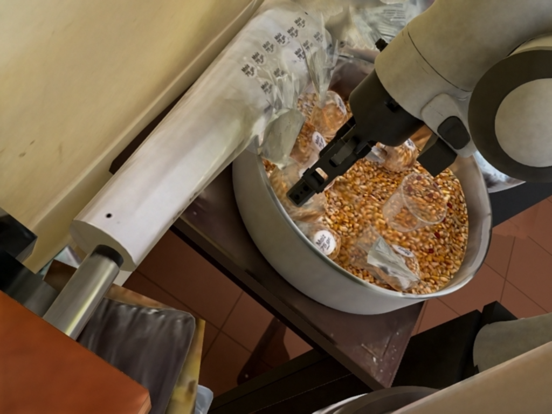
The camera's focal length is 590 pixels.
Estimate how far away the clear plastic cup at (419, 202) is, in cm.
82.2
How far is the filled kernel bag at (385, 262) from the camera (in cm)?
70.1
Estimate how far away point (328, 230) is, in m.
0.716
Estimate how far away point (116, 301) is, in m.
0.414
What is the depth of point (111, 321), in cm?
40.2
